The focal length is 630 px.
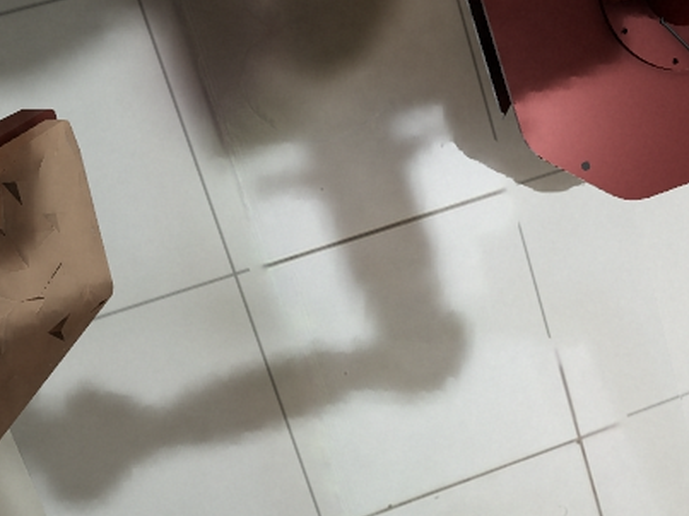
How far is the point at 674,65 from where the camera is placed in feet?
2.660

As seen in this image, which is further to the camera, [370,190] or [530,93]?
[370,190]

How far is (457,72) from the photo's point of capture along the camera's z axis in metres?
1.046

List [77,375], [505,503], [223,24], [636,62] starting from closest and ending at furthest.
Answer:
1. [636,62]
2. [223,24]
3. [77,375]
4. [505,503]

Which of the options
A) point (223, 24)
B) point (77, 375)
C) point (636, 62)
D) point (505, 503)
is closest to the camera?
point (636, 62)

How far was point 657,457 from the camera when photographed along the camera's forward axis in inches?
47.75

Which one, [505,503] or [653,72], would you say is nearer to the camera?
[653,72]

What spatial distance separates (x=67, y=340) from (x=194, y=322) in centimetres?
107.7

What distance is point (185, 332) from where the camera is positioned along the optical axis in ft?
3.686

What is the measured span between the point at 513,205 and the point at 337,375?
0.435m

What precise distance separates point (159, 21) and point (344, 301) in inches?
21.77

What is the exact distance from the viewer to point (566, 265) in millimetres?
1125

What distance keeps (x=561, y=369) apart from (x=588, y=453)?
182 millimetres

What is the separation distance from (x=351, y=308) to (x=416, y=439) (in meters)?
0.279

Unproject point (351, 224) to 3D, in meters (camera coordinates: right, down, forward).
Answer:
(0.014, -0.059, 1.095)

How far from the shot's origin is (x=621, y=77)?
2.696 ft

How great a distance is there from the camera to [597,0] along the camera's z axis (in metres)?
0.799

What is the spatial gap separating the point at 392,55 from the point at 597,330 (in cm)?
63.4

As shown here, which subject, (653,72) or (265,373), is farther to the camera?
(265,373)

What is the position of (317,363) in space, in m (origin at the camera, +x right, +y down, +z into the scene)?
(-0.044, 0.183, 1.144)

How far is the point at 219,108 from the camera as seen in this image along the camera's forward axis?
1047mm

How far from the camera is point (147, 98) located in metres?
1.040

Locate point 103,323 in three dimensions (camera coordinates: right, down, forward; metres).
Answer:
(-0.394, 0.105, 1.115)
